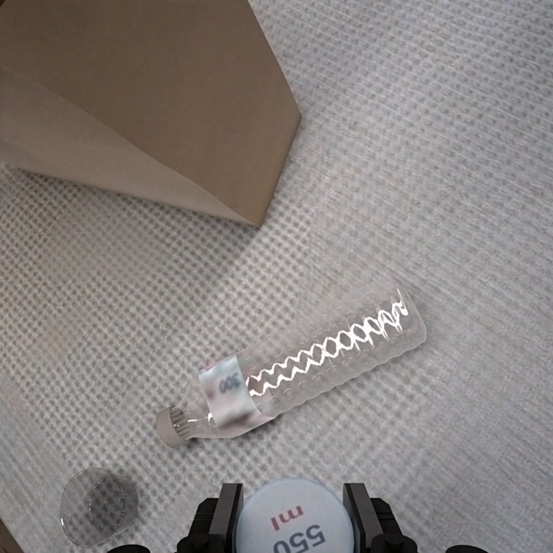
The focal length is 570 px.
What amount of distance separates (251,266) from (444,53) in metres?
0.241

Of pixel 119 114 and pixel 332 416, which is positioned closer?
pixel 119 114

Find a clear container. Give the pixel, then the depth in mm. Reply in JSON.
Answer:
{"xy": [91, 523], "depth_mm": 455}

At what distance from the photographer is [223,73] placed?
380 mm

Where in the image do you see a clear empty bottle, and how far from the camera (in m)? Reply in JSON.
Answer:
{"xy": [312, 369], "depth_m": 0.385}

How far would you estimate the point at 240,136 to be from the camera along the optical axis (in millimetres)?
420

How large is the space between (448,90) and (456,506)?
0.319 m

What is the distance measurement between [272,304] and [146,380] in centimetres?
12.5

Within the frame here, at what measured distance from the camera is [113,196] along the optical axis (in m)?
0.547

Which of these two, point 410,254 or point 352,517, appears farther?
point 410,254

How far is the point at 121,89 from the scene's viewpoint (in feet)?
0.985

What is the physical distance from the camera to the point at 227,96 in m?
0.391

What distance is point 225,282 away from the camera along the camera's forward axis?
0.482 m

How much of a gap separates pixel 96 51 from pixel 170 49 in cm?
5.9

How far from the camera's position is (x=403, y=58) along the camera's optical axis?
48.9 cm

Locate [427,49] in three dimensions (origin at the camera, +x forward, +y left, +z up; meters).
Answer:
(0.484, -0.129, 0.193)

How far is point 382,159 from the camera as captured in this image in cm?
46.8

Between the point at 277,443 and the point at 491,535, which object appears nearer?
the point at 491,535

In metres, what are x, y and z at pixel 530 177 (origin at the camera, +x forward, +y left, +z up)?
(0.426, -0.190, 0.074)
